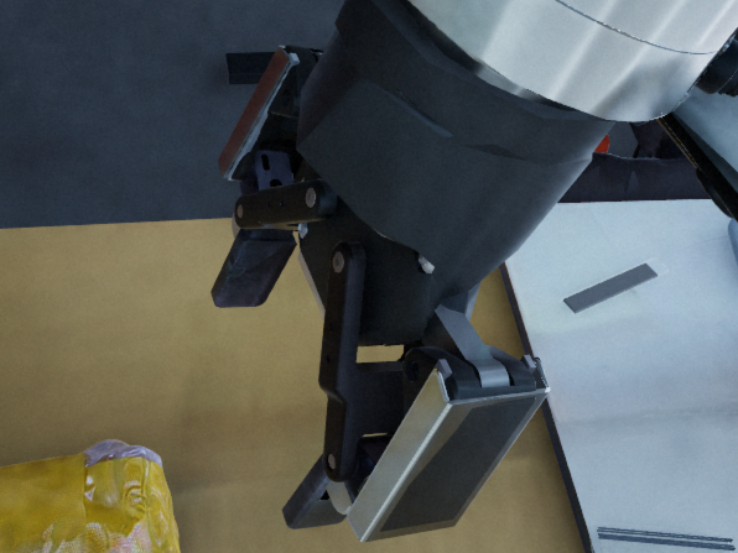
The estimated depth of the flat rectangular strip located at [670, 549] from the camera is 38 cm.
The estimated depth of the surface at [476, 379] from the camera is 22 cm.
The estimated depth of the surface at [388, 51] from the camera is 20 cm.
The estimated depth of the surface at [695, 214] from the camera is 53 cm.
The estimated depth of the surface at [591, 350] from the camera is 45 cm.
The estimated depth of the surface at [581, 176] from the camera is 53 cm.
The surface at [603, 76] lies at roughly 18 cm from the camera.
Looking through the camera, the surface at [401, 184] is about 21 cm away.
